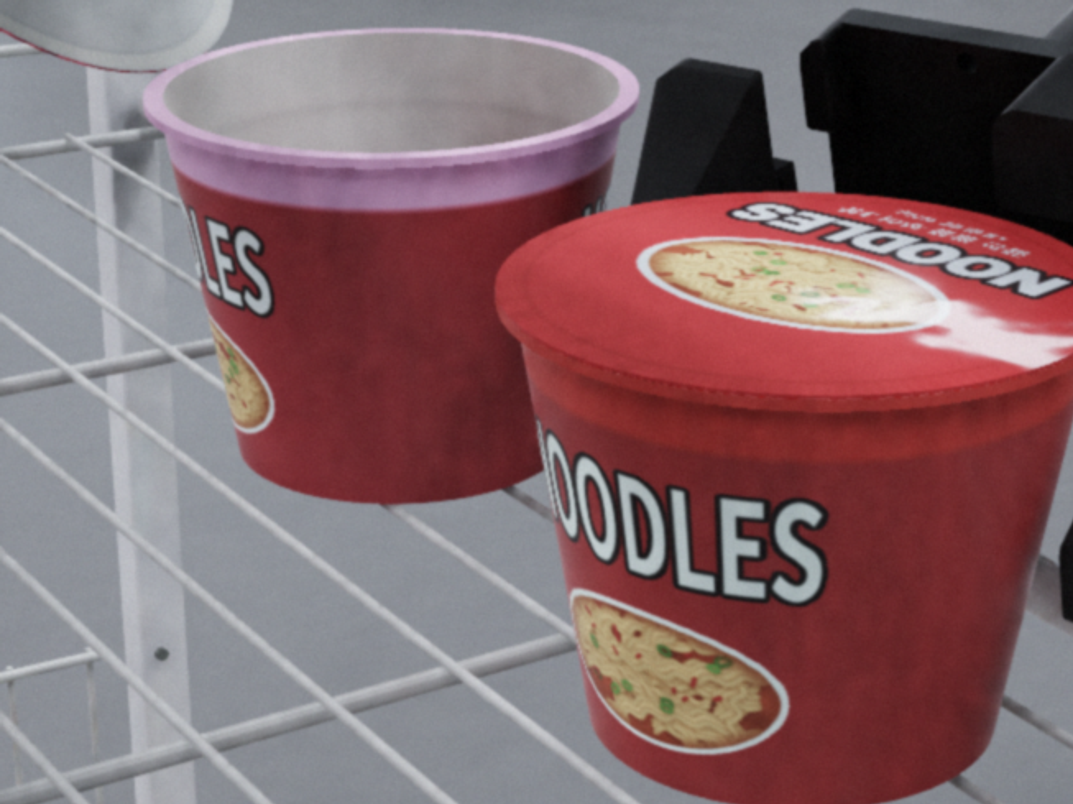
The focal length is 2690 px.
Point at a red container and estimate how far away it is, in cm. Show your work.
Location: (824, 546)
Endpoints: (550, 501), (1053, 501)
Apparent span = 1053 - 550 = 503 px
Physical span ≈ 7.5 cm
Distance = focal length * physical span / apparent span = 2690 * 7.5 / 503 = 40.1 cm
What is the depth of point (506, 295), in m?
0.40
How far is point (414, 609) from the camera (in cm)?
182.2
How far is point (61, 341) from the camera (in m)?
2.30
